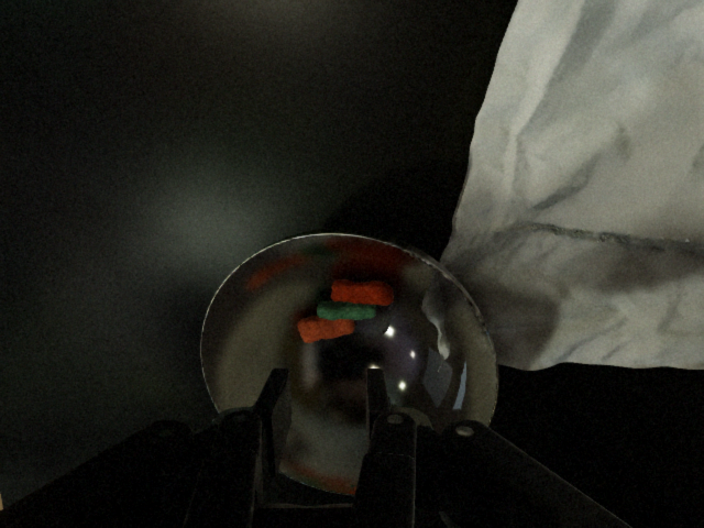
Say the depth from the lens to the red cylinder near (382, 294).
about 20.8 cm
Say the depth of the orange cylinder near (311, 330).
about 21.8 cm
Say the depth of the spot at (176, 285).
about 24.1 cm
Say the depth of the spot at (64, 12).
about 20.2 cm
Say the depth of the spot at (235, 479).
about 8.7 cm
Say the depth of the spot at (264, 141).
about 20.5 cm
